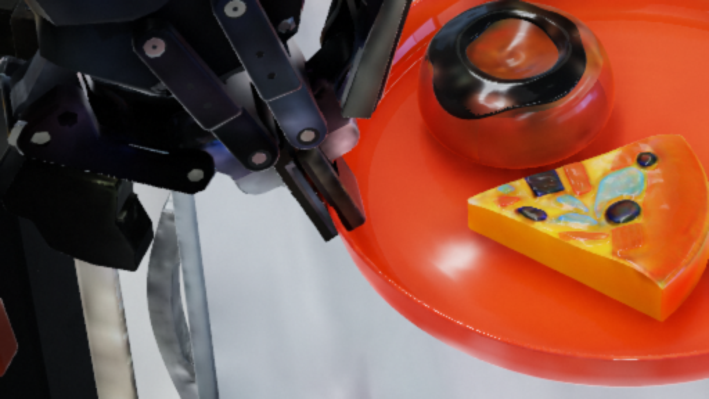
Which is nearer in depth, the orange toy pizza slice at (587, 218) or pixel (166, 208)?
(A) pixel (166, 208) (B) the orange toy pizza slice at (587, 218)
B
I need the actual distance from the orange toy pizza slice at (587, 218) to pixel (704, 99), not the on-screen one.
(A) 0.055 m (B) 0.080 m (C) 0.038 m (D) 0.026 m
B
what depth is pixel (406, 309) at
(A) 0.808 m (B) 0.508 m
A
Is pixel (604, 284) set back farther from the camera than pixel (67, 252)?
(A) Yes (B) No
B
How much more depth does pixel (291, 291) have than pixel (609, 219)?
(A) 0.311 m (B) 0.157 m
A
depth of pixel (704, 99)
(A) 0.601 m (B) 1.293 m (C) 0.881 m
C
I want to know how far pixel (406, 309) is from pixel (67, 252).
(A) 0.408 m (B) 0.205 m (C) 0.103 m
A
